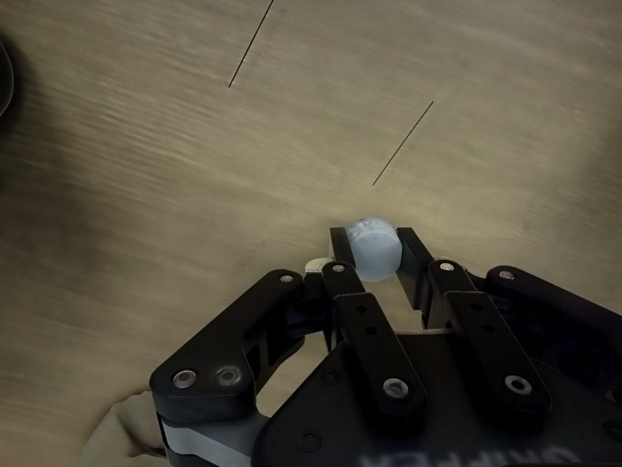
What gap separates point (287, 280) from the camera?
11.7 centimetres

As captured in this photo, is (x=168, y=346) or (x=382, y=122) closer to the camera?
(x=382, y=122)

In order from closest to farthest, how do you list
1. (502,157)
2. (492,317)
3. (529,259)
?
(492,317)
(502,157)
(529,259)

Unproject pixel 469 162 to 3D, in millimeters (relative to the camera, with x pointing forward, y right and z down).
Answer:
(189, 84, -38)

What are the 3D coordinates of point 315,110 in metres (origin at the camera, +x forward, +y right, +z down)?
(0.176, 0.002, -0.061)

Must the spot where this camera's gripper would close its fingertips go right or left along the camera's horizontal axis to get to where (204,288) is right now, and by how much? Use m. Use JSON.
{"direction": "left", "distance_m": 0.092}

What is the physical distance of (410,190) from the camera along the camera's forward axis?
0.194m

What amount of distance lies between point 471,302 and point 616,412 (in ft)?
0.118

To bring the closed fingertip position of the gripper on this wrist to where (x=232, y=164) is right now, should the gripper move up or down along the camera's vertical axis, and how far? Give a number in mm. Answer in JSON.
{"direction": "up", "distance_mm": 41}

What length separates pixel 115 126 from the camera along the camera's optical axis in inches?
6.92

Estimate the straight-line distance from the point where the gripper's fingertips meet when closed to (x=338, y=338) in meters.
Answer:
0.075

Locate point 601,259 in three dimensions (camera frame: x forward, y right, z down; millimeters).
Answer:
(216, 177, 16)

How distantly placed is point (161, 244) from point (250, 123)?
3.38 inches

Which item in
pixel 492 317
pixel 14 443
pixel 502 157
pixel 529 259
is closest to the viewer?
pixel 492 317

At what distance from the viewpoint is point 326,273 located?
0.396 feet

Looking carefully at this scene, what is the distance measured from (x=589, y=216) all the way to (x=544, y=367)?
0.164 metres

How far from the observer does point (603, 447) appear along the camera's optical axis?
6.7 centimetres

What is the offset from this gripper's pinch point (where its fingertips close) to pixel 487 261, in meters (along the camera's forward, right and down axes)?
(0.043, 0.078, 0.012)

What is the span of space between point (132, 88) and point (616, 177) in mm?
258

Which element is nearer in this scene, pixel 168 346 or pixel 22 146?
pixel 22 146

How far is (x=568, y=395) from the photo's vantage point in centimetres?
7.8

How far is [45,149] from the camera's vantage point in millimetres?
179

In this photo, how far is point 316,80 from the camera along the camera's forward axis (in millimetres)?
171

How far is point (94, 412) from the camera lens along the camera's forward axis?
25.1cm

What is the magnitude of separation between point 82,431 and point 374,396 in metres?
0.281

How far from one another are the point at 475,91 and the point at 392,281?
11.2cm

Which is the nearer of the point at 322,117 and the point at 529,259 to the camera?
the point at 322,117
